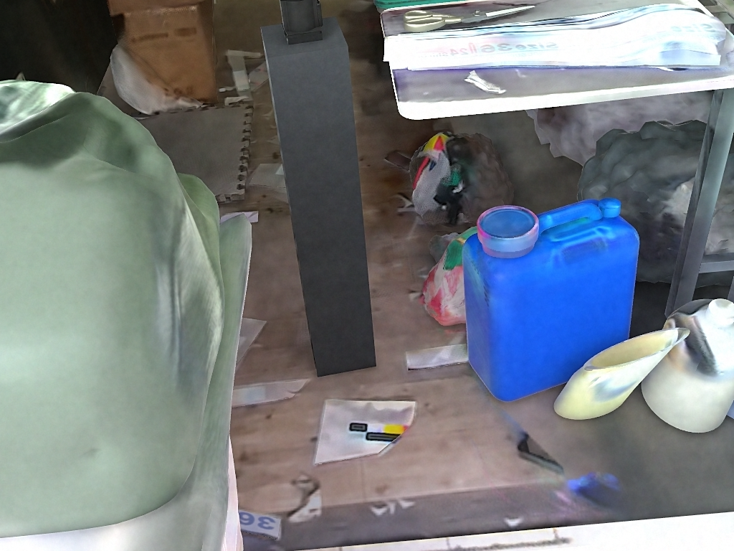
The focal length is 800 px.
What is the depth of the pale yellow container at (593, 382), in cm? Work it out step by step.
True size ≈ 26.1 cm
Edges: (568, 418), (655, 331)
Size in the image = √((655 - 568)² + (418 - 331)²) = 123 px
Depth = focal length · true size / size in the image = 800 · 26.1 / 123 = 169.8 cm
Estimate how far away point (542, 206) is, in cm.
233.2
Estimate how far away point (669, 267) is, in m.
1.935
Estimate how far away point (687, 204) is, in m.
1.825
